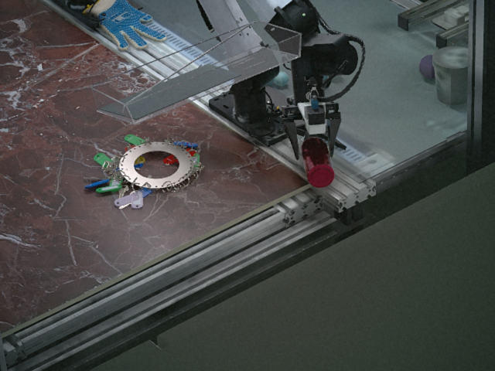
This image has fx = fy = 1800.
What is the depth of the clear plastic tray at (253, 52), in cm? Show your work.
Actual size: about 37.0 cm
Opposite edges: (96, 111), (298, 32)
Size in pixels = sqrt((298 - 96)^2 + (111 - 32)^2) = 217 px
Distance from the camera = focal length * actual size / size in pixels = 1800 * 37.0 / 217 = 306.9 cm
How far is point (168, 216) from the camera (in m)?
3.29
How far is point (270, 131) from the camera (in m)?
3.48
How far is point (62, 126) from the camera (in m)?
3.56
